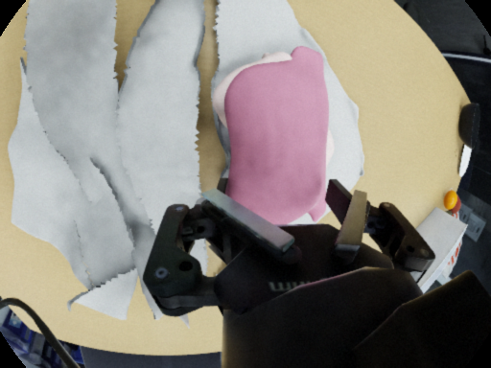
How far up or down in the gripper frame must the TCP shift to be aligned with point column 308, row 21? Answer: Up 17.7cm.
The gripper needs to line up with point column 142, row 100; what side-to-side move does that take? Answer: Left 12.0cm.
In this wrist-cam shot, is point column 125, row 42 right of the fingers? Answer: No.
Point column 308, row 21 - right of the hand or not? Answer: Yes.
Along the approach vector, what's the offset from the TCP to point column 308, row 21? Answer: 8.8cm.
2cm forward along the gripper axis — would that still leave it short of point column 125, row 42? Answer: Yes.
